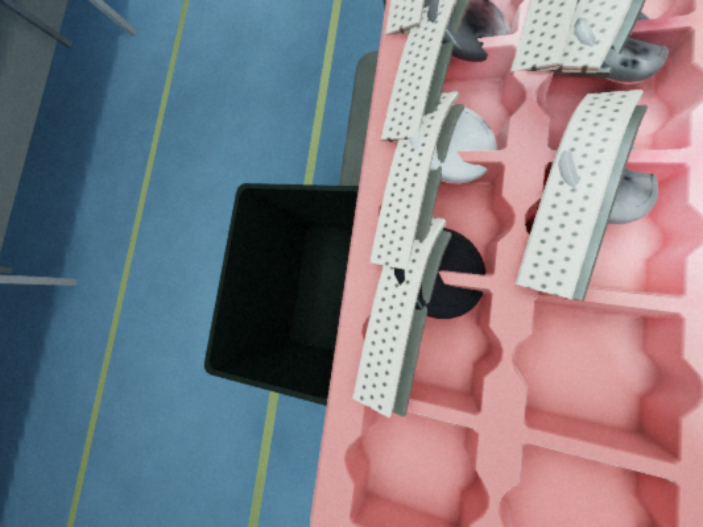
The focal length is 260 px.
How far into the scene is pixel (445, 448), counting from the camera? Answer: approximately 14.2 centimetres
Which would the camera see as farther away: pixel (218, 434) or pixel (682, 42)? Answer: pixel (218, 434)
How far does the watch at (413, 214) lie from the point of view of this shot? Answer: approximately 13.3 centimetres
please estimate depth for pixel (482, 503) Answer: approximately 11.8 centimetres
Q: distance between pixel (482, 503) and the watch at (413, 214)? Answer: approximately 14.5 centimetres
